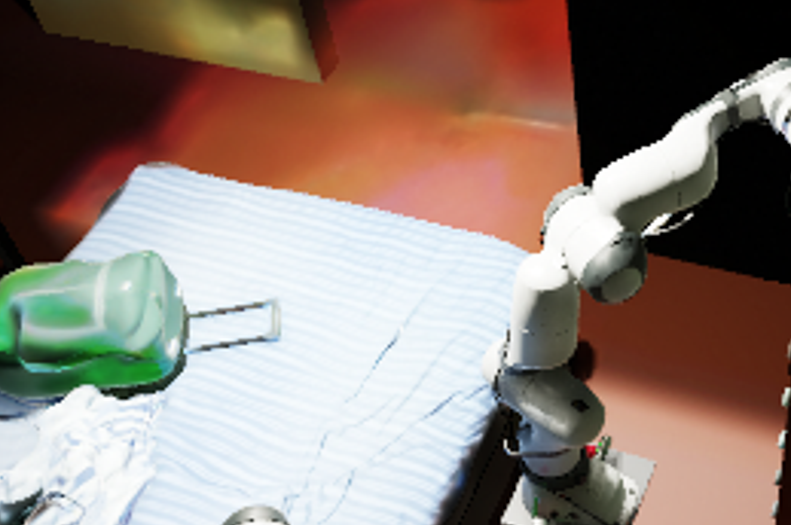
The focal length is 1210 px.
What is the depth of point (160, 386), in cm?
269.2
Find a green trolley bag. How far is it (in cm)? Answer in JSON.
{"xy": [59, 318], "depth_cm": 259.6}
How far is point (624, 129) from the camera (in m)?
3.00
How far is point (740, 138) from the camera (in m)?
2.86
